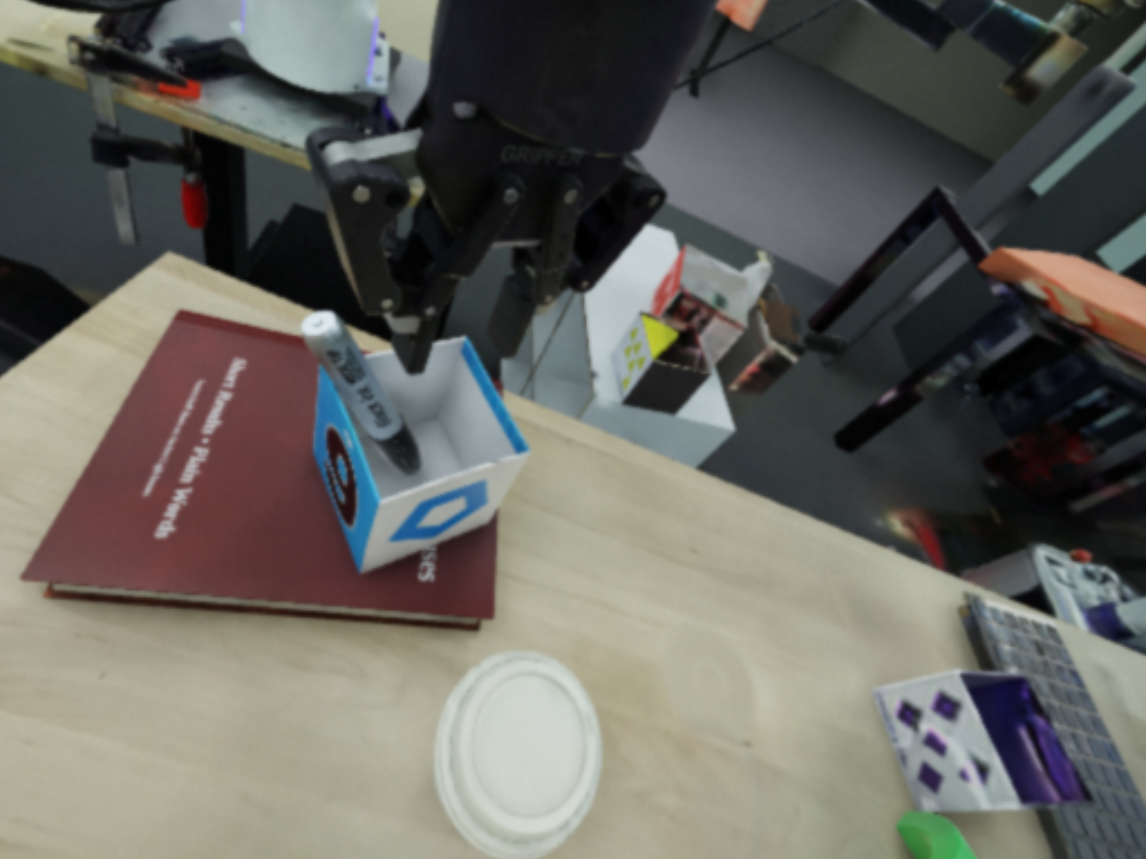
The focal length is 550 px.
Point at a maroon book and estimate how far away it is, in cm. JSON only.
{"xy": [160, 517], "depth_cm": 30.7}
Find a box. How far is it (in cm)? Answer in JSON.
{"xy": [681, 383], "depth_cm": 91.8}
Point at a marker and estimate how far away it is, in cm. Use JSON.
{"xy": [359, 374], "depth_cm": 29.0}
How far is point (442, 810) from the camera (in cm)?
30.2
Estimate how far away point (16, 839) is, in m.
0.241
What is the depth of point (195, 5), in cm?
74.6
